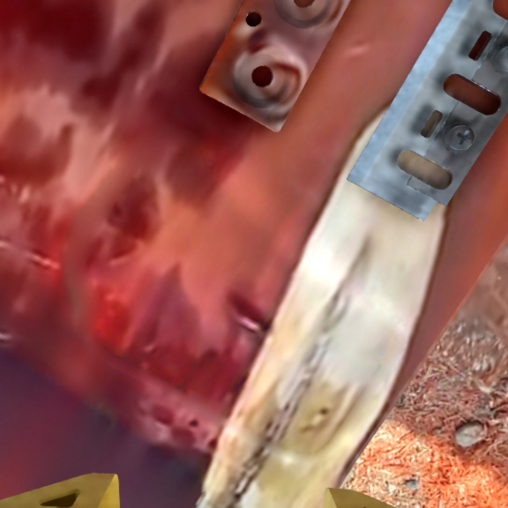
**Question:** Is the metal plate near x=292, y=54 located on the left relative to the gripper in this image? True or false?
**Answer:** False

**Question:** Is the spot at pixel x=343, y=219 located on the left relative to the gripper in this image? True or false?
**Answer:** False

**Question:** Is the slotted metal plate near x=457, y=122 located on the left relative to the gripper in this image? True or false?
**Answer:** False

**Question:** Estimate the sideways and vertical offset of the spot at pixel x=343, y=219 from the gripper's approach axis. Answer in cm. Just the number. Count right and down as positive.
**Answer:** (3.9, -1.9)

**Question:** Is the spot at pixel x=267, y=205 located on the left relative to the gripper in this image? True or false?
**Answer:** False

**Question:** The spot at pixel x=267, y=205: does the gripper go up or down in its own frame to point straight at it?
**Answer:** up

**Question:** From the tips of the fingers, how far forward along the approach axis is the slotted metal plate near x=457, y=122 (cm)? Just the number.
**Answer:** 10.5

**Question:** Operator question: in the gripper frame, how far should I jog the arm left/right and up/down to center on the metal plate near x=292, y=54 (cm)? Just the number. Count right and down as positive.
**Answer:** (1.8, -7.2)

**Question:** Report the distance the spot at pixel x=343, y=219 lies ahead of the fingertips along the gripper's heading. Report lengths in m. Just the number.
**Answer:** 0.104

